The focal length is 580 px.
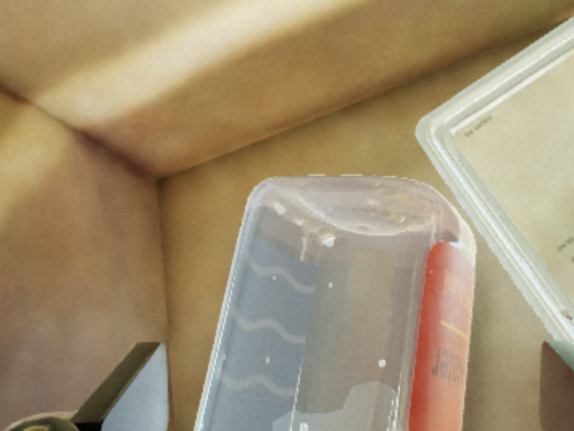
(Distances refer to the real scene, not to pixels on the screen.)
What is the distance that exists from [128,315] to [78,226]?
0.118 feet

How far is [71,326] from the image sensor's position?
189 millimetres

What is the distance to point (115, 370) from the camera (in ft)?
0.405

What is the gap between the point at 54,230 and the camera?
196 millimetres

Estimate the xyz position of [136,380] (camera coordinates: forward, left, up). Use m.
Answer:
(0.119, 0.029, -0.032)

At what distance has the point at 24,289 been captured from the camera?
17.7 centimetres

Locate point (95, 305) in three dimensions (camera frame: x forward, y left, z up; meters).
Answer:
(0.202, 0.062, -0.029)

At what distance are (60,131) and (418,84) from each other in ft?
0.437

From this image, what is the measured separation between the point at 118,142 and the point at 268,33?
0.080m

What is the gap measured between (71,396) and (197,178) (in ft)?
0.338

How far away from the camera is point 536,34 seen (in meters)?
0.206

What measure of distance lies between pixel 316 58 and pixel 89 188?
0.095 meters

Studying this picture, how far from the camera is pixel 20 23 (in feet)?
0.568

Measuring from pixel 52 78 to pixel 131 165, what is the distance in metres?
0.060

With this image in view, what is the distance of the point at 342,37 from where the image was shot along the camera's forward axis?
0.196 m

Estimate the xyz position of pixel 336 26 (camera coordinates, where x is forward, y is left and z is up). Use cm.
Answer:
(19.1, -1.7, 6.3)

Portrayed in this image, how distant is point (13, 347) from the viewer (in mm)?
168

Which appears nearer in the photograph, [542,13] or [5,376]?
[5,376]

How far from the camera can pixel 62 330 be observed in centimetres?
18.5
